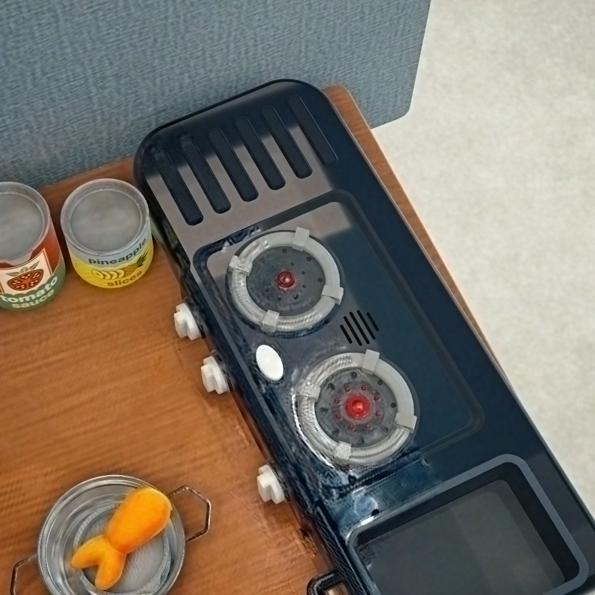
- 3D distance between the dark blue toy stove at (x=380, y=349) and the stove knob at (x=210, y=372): 13 centimeters
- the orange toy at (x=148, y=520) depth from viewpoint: 83 centimeters
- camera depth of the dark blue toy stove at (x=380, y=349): 91 centimeters
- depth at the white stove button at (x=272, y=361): 90 centimeters
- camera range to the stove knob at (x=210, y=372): 91 centimeters
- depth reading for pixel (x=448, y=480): 86 centimeters
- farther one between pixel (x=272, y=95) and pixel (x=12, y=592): Pixel (x=272, y=95)
